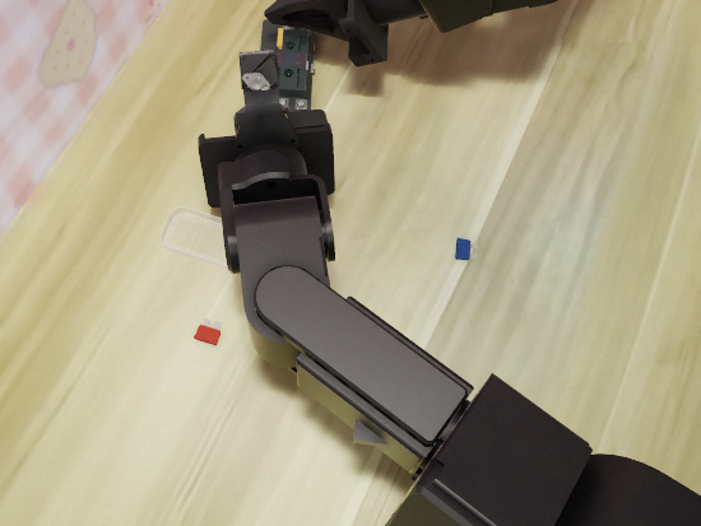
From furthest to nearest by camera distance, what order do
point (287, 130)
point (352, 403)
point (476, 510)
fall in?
point (287, 130)
point (352, 403)
point (476, 510)

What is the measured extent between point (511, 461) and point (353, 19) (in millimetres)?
347

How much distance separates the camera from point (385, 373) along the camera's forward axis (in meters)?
0.493

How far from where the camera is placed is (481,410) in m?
0.486

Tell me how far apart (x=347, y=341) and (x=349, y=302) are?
0.088 feet

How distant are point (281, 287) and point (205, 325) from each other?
0.485 feet

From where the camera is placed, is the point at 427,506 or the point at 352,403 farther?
the point at 352,403

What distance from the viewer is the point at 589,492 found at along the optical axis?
48.4 cm

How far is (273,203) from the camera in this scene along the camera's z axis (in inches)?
21.89

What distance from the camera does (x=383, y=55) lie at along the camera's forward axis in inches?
25.71

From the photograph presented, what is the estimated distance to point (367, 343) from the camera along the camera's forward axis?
500mm

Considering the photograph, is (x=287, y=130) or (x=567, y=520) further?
(x=287, y=130)

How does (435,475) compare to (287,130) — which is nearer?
(435,475)

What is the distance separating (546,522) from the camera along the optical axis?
0.452 meters

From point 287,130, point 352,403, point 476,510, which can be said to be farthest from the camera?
point 287,130

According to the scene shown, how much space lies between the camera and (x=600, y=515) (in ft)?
1.530

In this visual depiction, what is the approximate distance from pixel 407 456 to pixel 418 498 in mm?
48

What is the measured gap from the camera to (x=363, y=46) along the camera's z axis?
65.2 centimetres

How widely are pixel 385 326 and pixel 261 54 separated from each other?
0.205 meters

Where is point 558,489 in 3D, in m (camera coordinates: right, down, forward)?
(0.122, 0.133, 0.466)

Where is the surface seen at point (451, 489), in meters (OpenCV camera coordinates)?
(0.057, 0.128, 0.451)

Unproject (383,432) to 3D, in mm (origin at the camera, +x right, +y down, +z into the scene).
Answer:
(20, 104, 496)

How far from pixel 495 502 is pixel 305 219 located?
8.66 inches
